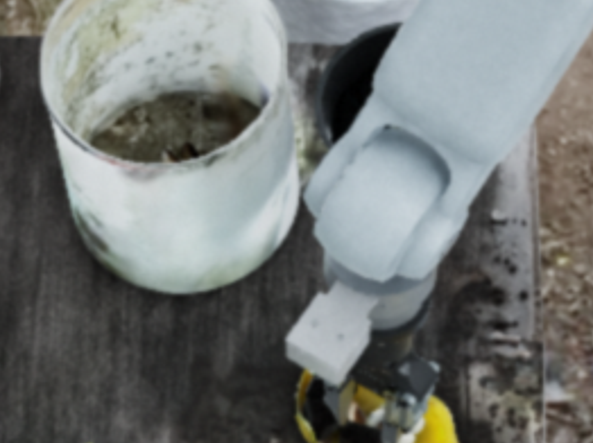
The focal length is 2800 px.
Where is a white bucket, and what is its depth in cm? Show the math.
Position in the image: (216, 87)
Edge pixels: (54, 133), (291, 112)
Span in the image = sqrt((291 - 54)**2 + (133 - 112)**2) = 238 px
Real span ~ 17.4 cm
Distance from the camera = focal length * real span / span in the image = 2800 * 17.4 / 238 = 204.7 cm
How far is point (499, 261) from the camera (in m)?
2.146
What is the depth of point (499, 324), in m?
2.123
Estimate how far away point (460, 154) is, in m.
1.750
